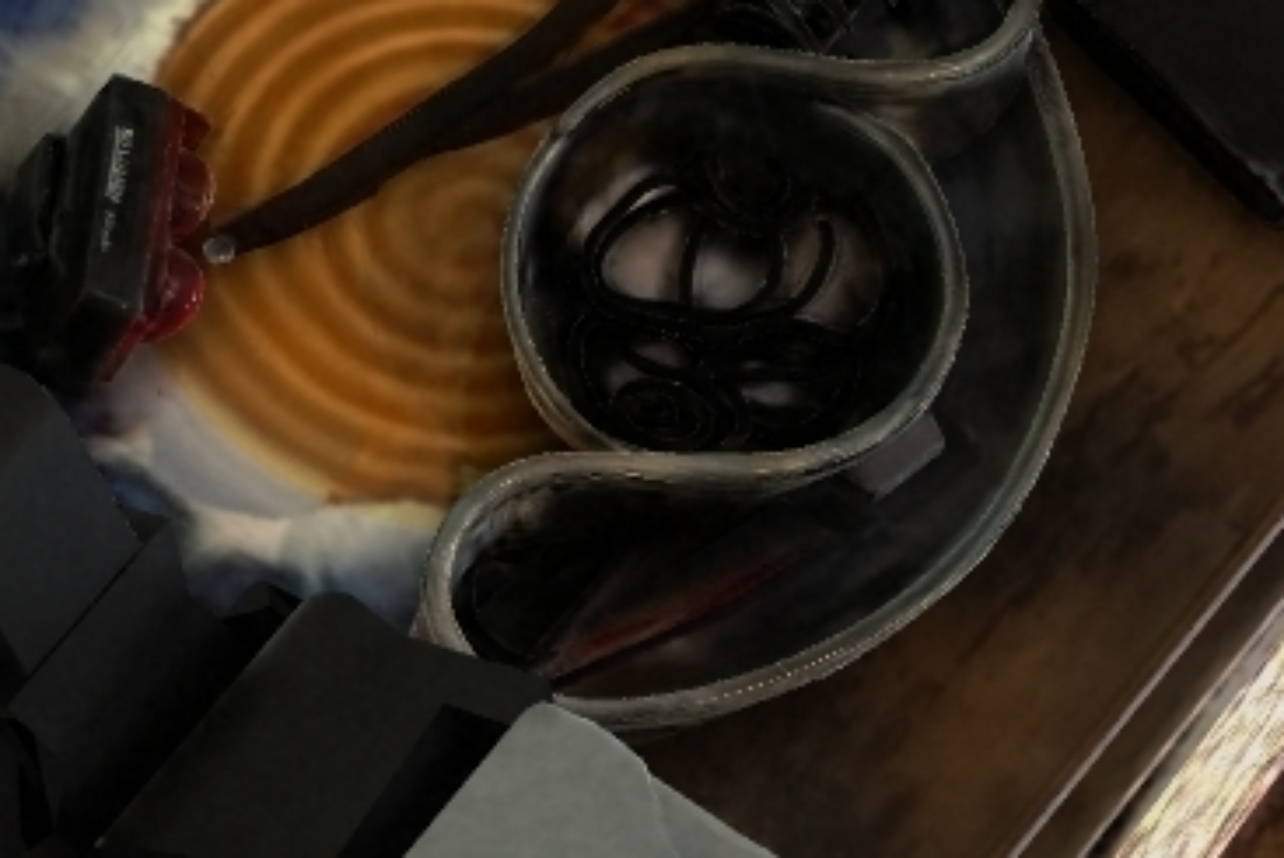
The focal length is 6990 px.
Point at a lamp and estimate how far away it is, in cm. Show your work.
Position in the image: (71, 243)
Endpoints: (86, 381), (131, 77)
Span in pixels = √((131 - 86)² + (381 - 77)²) = 307 px
Physical span ≈ 6.8 cm
Depth = focal length × physical span / span in pixels = 6990 × 6.8 / 307 = 154.8 cm
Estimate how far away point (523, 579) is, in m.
1.511
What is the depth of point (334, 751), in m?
1.256
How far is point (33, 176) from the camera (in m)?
1.528
